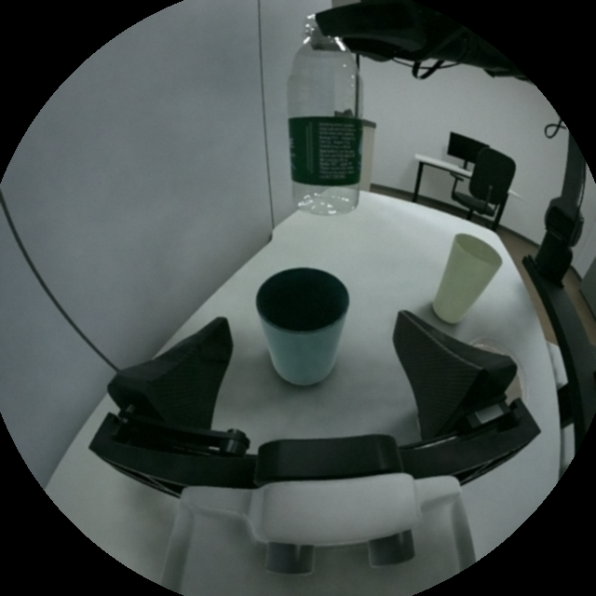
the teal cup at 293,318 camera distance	23.4 centimeters
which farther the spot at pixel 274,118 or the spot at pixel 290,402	the spot at pixel 274,118
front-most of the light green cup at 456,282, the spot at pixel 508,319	the light green cup at 456,282
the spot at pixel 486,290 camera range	31.0 centimeters
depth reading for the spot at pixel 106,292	17.9 centimeters
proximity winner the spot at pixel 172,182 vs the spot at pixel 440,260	the spot at pixel 172,182
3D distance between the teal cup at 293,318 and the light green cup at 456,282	20.5 centimeters
